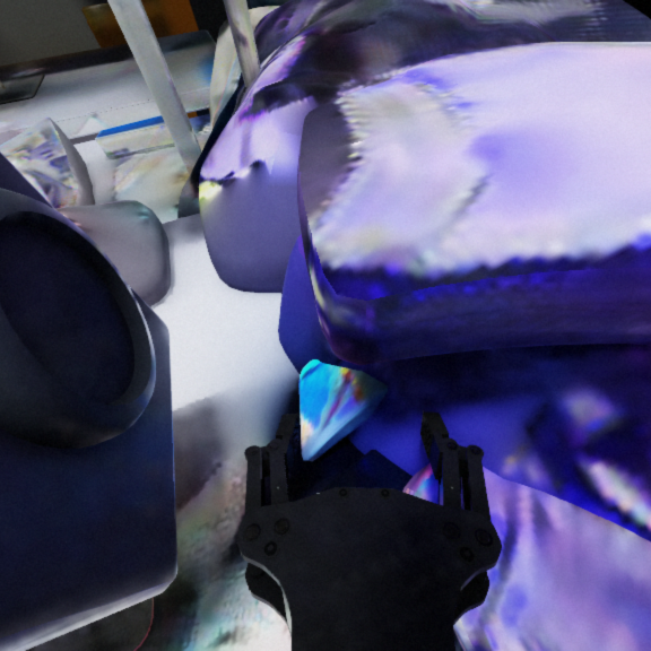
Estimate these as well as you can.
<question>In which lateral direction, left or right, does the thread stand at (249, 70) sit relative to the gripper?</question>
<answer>left</answer>
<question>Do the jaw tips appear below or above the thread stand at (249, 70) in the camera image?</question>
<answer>below</answer>
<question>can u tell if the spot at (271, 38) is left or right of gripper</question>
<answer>left</answer>
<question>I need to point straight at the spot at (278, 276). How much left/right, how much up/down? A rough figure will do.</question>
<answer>left: 7 centimetres, up: 5 centimetres</answer>
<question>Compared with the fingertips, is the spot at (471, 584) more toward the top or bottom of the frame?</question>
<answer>bottom</answer>
